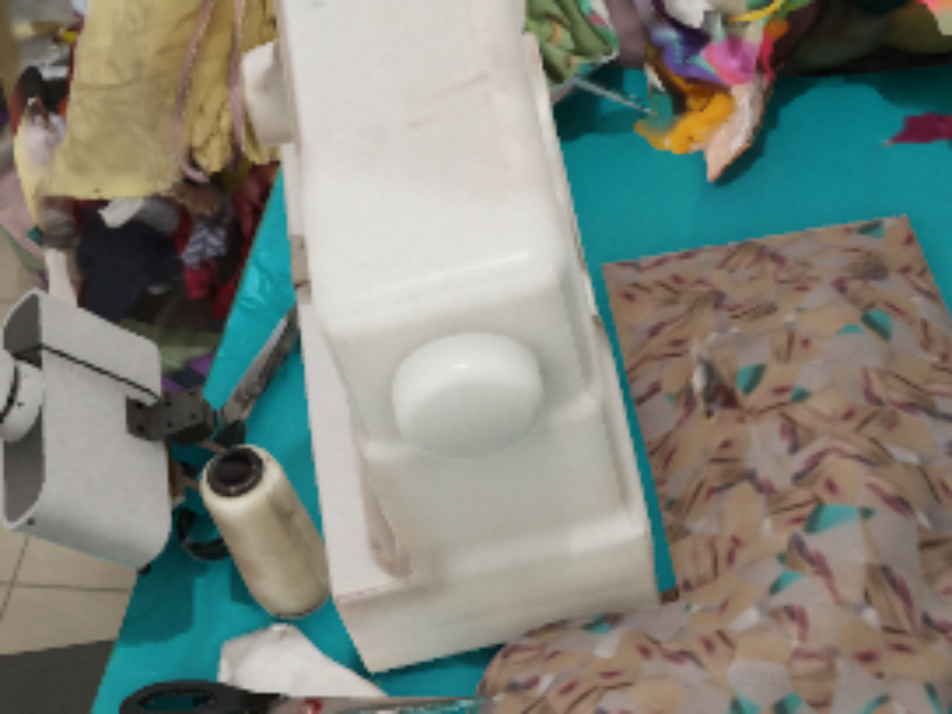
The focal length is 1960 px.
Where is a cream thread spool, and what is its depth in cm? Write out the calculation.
Location: (239, 509)
Edges: (231, 550), (307, 511)
Size in pixels = √((307 - 231)² + (550 - 511)²) = 85 px
Physical size ≈ 5.1 cm
Distance = focal length × physical size / size in pixels = 1960 × 5.1 / 85 = 117.6 cm
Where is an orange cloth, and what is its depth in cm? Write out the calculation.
Location: (687, 110)
Edges: (649, 143), (686, 84)
Size in pixels = √((686 - 649)² + (143 - 84)²) = 70 px
Physical size ≈ 4.6 cm
Distance = focal length × physical size / size in pixels = 1960 × 4.6 / 70 = 128.8 cm
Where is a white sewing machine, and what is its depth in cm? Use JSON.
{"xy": [463, 337], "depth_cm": 92.1}
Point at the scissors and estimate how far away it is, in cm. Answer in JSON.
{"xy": [225, 708], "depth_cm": 115.8}
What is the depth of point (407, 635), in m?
1.13
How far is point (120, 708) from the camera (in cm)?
118.2
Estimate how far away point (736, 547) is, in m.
1.09
